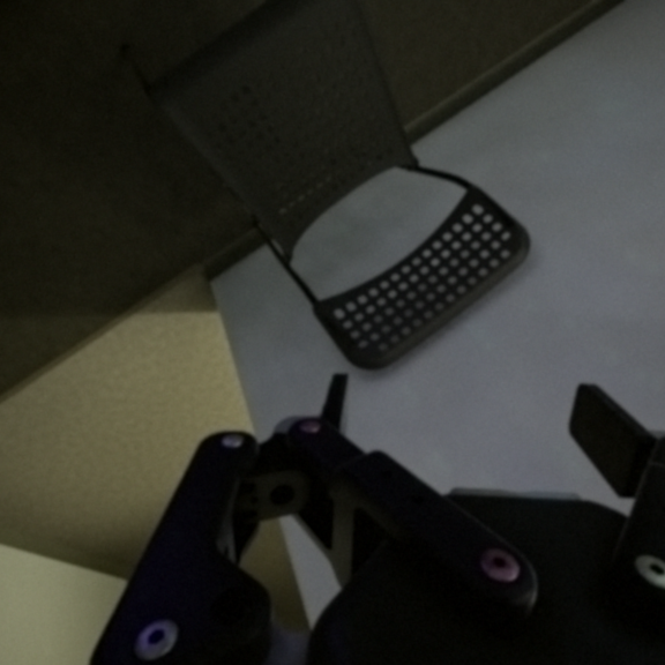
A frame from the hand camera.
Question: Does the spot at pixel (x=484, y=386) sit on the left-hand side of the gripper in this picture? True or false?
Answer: false

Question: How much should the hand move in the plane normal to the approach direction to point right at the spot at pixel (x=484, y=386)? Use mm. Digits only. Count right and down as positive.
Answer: [+121, +191]

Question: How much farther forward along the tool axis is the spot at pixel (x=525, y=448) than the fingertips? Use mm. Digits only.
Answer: 287

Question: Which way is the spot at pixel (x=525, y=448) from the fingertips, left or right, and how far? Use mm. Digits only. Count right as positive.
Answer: +152

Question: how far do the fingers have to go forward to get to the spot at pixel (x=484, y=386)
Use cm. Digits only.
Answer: 38.5

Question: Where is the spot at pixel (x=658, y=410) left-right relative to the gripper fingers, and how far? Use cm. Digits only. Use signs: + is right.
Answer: +29.4

